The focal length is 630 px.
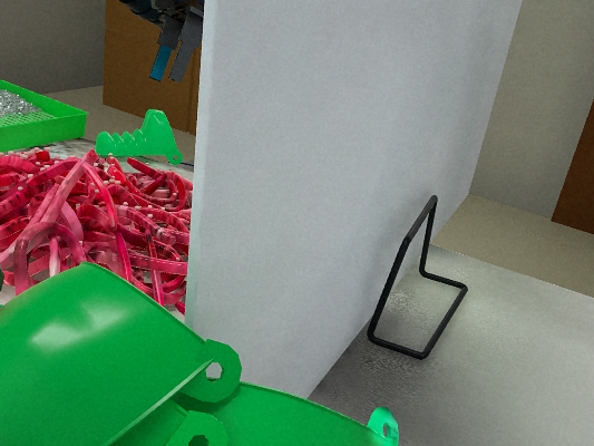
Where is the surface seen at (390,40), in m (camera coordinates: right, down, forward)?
(0.054, -0.105, 0.361)

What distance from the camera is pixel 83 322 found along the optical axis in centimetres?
18.5

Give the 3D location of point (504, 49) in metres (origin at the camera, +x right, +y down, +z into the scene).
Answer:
(0.257, -0.215, 0.770)

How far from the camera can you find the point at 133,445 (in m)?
0.189

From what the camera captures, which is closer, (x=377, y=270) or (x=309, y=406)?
(x=309, y=406)

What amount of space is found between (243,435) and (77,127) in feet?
2.370

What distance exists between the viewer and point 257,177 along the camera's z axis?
260 millimetres

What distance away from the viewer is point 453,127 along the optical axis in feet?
2.038

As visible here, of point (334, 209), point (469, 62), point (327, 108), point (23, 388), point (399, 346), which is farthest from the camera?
point (469, 62)

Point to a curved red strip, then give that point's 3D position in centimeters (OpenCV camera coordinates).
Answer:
(17, 262), at (-19.2, 2.7, 43.5)

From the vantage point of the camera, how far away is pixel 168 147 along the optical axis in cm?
80.3

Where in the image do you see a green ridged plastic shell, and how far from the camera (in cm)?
(156, 139), 79.8 cm

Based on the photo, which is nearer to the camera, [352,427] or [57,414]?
[57,414]

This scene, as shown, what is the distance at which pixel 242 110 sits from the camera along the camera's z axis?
0.759 feet

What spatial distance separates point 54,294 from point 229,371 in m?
0.059

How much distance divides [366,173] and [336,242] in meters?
0.050

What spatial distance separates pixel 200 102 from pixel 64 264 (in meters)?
0.316

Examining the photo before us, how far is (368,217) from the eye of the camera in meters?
0.437

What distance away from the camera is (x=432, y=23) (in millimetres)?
433
